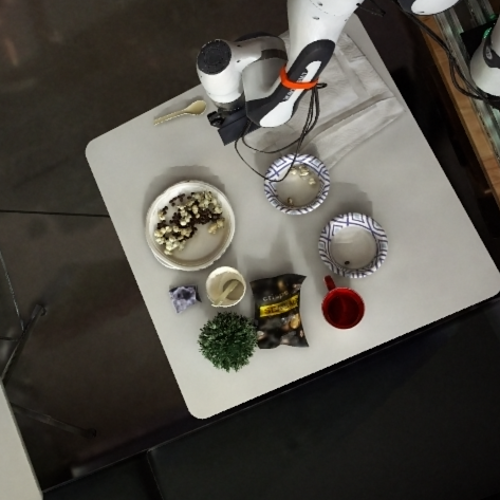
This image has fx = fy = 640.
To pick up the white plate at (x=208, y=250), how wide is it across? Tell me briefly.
Looks like 0.22 meters.

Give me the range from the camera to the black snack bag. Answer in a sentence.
I'd say 1.47 meters.

